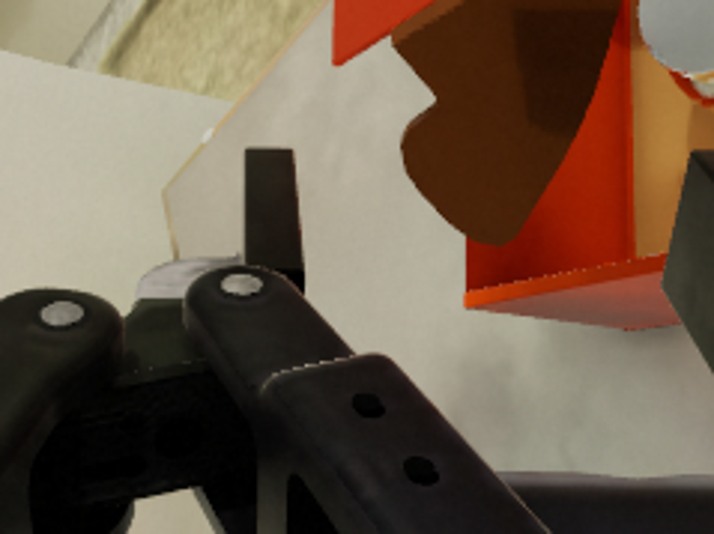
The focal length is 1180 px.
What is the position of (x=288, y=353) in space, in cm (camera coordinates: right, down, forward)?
(-0.6, 0.8, 11.0)

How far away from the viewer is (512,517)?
85 mm

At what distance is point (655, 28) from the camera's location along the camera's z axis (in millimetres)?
444

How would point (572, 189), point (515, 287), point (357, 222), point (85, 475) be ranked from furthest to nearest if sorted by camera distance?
1. point (357, 222)
2. point (572, 189)
3. point (515, 287)
4. point (85, 475)

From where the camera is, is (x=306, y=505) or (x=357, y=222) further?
(x=357, y=222)

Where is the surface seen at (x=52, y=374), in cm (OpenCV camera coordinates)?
(-2.8, 1.0, 10.6)

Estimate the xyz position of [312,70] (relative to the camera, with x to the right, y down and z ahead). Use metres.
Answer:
(-0.028, -0.119, 0.720)

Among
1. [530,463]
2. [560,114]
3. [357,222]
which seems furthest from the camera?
[357,222]

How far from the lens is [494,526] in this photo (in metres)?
0.084

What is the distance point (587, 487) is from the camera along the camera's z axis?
0.331 feet

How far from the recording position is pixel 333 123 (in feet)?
2.283

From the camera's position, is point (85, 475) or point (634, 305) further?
point (634, 305)

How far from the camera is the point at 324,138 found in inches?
27.57

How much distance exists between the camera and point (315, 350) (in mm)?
111

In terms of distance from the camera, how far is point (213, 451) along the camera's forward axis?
124 mm

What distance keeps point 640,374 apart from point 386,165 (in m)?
0.205

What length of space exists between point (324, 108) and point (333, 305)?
4.76 inches

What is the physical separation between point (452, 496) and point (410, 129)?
0.455 ft

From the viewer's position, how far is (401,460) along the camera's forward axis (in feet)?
0.296

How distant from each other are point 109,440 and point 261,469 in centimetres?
2.0

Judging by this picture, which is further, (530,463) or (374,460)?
(530,463)

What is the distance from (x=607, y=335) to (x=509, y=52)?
1.132 ft

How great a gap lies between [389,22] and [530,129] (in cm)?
3.1
